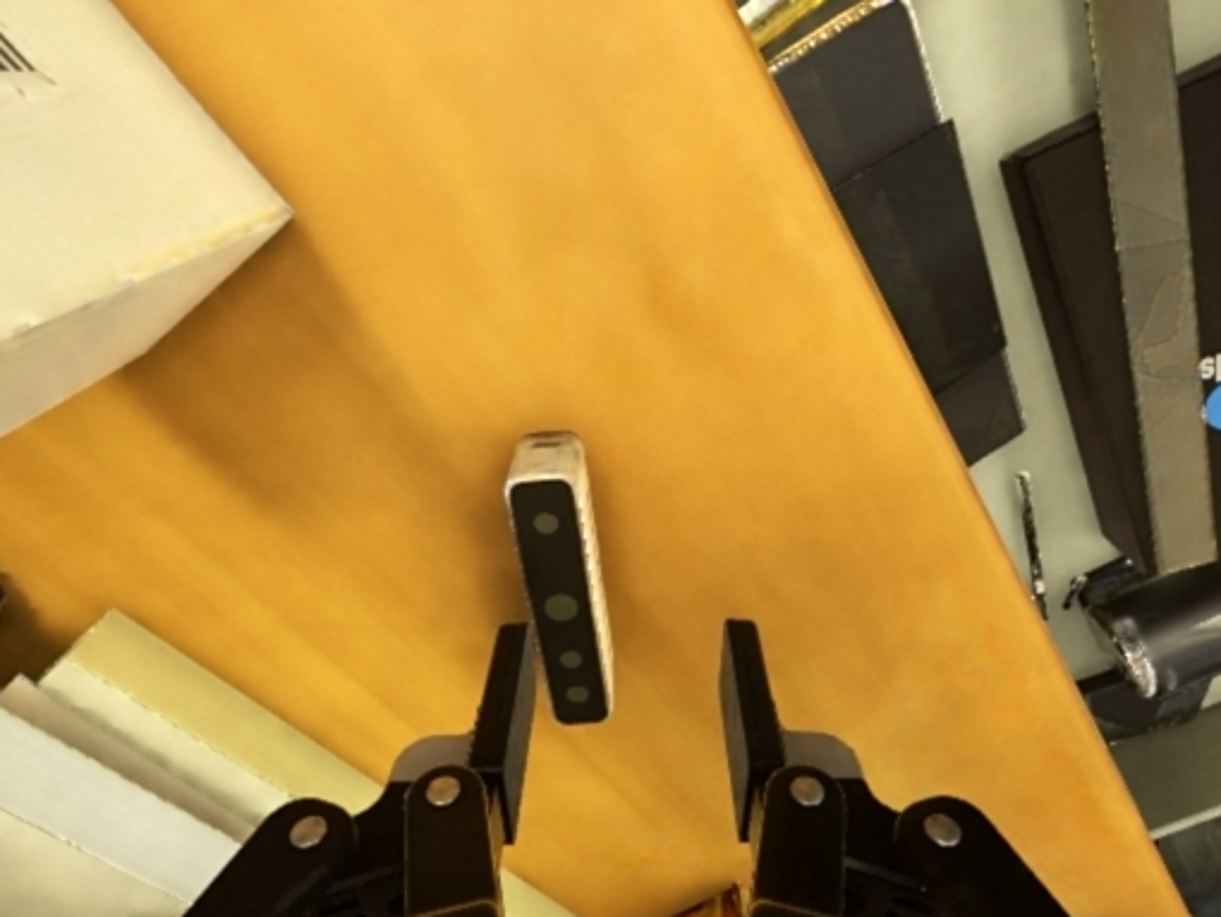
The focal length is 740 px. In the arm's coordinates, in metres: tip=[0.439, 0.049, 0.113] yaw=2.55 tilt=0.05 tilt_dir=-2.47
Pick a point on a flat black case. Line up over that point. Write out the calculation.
Flat black case: at (1047, 310)
Where the gripper would land: (625, 513)
Gap right in the image ≈ 0.185 m
Gap up in the image ≈ 0.016 m
Image right, in the arm's axes = (cos(yaw), sin(yaw)) = (cos(2.55), sin(2.55)) = (-0.830, 0.558)
Image up, in the arm's axes = (-sin(yaw), cos(yaw)) = (-0.558, -0.830)
Move = gap right · image right + gap up · image up = 0.185 · (-0.830, 0.558) + 0.016 · (-0.558, -0.830) = (-0.162, 0.090) m
New position = tip + move = (0.439, 0.049) + (-0.162, 0.090) = (0.277, 0.139) m
Distance to move = √((-0.162)² + 0.090²) = 0.185 m
Lined up already (within 0.02 m)? 0.185 ≥ 0.02, so no
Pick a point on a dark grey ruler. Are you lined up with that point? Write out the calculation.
Dark grey ruler: at (1145, 240)
Where the gripper would land: (625, 513)
Gap right in the image ≈ 0.205 m
Gap up in the image ≈ 0.047 m
Image right, in the arm's axes = (cos(yaw), sin(yaw)) = (cos(2.55), sin(2.55)) = (-0.830, 0.558)
Image up, in the arm's axes = (-sin(yaw), cos(yaw)) = (-0.558, -0.830)
Move = gap right · image right + gap up · image up = 0.205 · (-0.830, 0.558) + 0.047 · (-0.558, -0.830) = (-0.196, 0.075) m
New position = tip + move = (0.439, 0.049) + (-0.196, 0.075) = (0.243, 0.124) m
Distance to move = √((-0.196)² + 0.075²) = 0.210 m
Lined up (within 0.02 m)? 0.210 ≥ 0.02, so no
